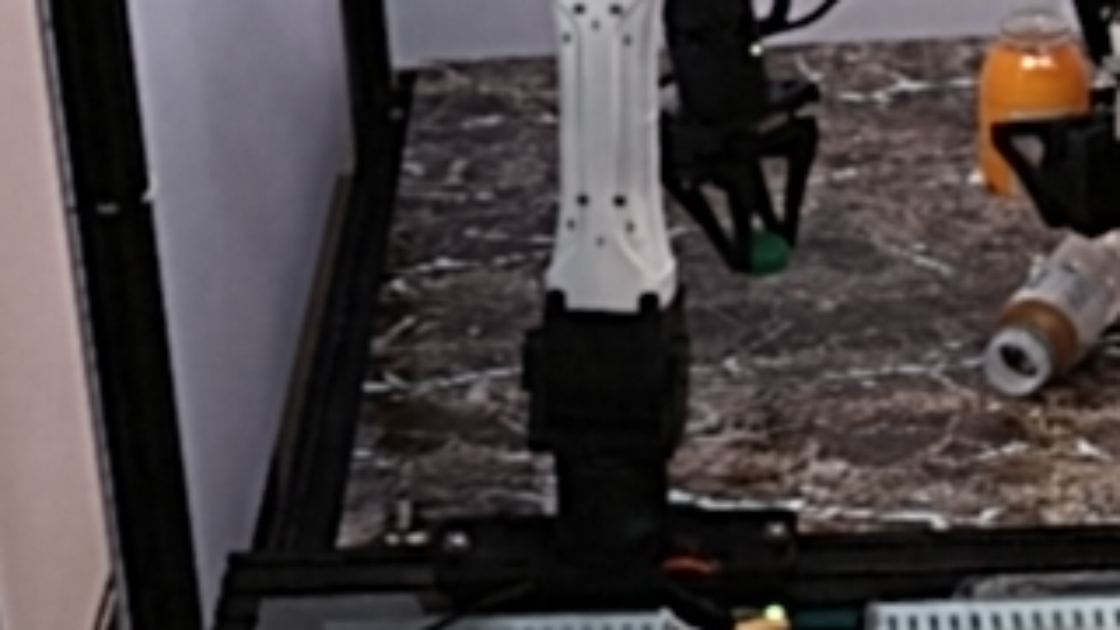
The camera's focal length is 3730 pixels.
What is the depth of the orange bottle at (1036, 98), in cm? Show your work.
True size ≈ 6.3 cm
Edges: (980, 98), (1088, 98)
Size in pixels = 1088 - 980 = 108 px
Depth = focal length × true size / size in pixels = 3730 × 6.3 / 108 = 217.6 cm
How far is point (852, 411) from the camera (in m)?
2.230
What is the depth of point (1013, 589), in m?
2.027
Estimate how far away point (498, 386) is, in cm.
229.3
